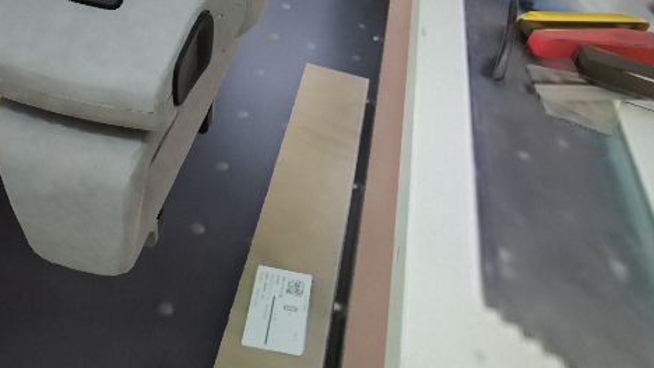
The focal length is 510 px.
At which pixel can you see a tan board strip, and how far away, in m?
[295, 252], 0.388 m

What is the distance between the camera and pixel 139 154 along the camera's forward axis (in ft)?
0.539

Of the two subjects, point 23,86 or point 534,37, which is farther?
point 534,37

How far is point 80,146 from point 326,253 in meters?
0.252

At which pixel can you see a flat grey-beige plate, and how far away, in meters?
(598, 104), 0.389 meters

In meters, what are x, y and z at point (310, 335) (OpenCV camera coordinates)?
(-0.011, 0.103, 0.349)

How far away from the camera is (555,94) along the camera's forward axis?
38.6 cm

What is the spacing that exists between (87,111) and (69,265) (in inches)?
3.02

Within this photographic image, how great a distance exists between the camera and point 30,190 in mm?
171

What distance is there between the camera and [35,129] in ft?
0.531

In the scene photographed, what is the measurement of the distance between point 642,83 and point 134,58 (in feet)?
1.295

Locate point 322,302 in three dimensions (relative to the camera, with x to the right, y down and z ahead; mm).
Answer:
(-4, 85, 366)

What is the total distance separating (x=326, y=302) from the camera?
1.202ft

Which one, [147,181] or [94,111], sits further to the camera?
[147,181]

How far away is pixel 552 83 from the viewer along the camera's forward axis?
395 millimetres

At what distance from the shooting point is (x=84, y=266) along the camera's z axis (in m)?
0.197

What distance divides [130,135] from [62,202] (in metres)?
0.035

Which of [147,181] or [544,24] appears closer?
[147,181]

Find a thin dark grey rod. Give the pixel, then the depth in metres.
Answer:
(500, 62), 0.389 metres

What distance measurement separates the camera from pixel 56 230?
18.2cm
